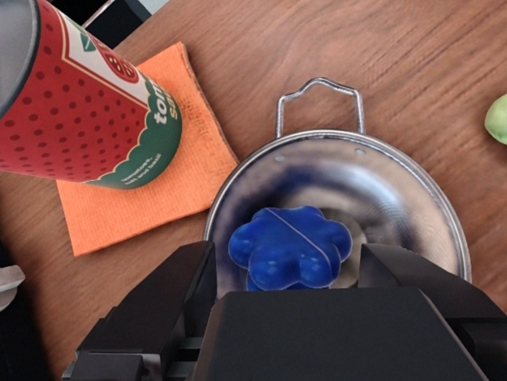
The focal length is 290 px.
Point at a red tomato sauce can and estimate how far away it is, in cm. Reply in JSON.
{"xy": [32, 97], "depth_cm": 8.7}
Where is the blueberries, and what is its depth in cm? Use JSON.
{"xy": [289, 246], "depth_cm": 10.2}
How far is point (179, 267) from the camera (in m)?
0.085
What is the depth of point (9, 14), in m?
0.103
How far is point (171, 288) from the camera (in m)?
0.074
